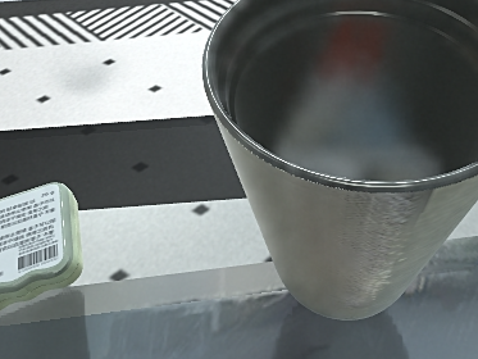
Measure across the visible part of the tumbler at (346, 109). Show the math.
Real span ≈ 8.5 cm
Edge pixels: (224, 11), (470, 209)
Span in pixels = √((470 - 224)² + (209 - 11)²) = 316 px
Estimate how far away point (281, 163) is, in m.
0.092
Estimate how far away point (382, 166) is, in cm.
19.9
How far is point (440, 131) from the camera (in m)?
0.159
